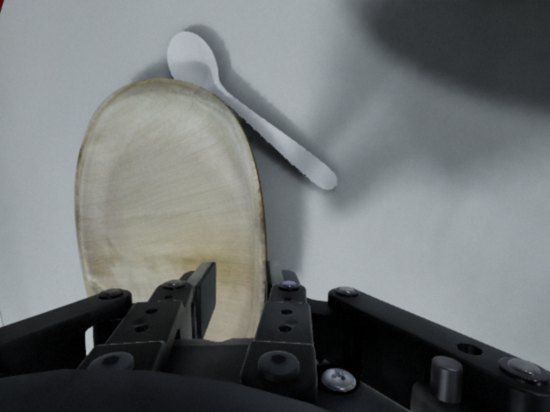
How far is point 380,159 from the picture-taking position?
0.530 feet

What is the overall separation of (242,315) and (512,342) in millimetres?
141

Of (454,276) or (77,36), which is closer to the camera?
(454,276)

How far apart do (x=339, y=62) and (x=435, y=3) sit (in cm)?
4.7

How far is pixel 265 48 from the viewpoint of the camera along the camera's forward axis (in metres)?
0.195

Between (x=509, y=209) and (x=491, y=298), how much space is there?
0.128 ft

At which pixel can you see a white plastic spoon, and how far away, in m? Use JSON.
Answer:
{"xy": [182, 50], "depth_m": 0.232}

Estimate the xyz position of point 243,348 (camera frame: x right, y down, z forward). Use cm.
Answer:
(-0.7, 3.2, 7.1)

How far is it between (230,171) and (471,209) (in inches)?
5.47

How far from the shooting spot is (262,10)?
0.194m

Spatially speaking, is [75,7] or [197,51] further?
[75,7]

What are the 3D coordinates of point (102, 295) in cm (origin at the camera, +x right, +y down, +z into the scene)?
(-5.3, 2.8, 9.5)

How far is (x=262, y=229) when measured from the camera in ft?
0.553

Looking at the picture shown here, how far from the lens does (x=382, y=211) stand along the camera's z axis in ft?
0.535

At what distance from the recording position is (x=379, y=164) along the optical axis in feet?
0.532

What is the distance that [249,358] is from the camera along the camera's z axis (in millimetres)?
52

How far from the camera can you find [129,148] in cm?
27.8

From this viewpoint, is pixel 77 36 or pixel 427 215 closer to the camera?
pixel 427 215
